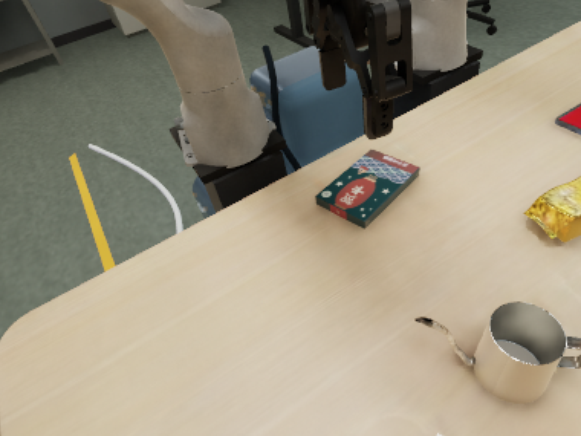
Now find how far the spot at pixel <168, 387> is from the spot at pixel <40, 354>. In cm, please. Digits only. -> 19.3
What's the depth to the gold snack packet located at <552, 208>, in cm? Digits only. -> 50.7
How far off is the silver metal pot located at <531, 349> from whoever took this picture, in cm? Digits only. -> 42.8
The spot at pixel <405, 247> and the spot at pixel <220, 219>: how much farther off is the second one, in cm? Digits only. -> 10.2
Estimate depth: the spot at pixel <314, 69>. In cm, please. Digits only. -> 91.4
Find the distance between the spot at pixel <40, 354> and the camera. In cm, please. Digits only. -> 53.8
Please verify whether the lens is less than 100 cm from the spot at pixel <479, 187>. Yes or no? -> Yes.
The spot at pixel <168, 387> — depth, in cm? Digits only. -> 47.5
